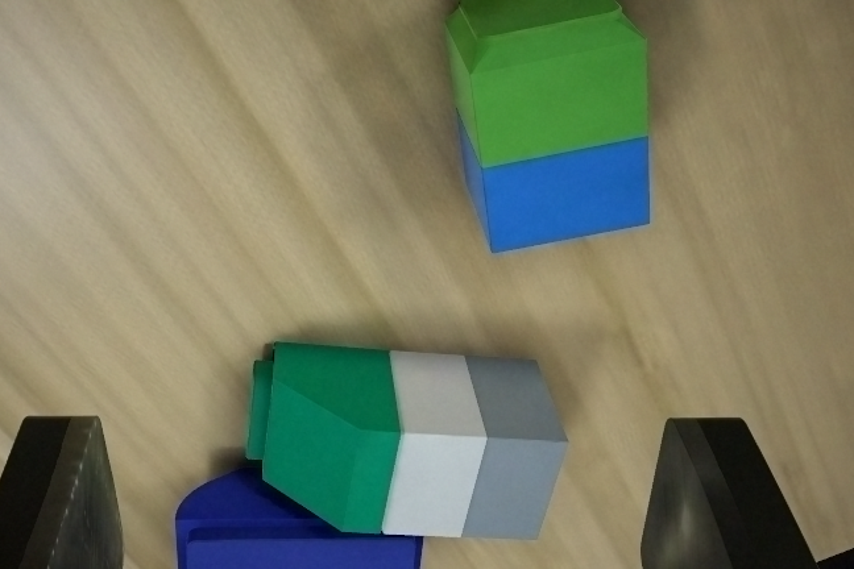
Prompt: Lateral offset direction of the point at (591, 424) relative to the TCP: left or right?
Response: Easy: right.

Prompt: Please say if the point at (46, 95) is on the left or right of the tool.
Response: Left, no doubt.

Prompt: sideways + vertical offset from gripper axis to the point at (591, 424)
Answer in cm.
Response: The gripper should go 6.2 cm right and 9.5 cm down.

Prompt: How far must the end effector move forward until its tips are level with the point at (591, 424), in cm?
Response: Approx. 12.2 cm.

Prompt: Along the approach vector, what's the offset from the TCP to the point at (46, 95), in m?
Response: 0.112 m or so.

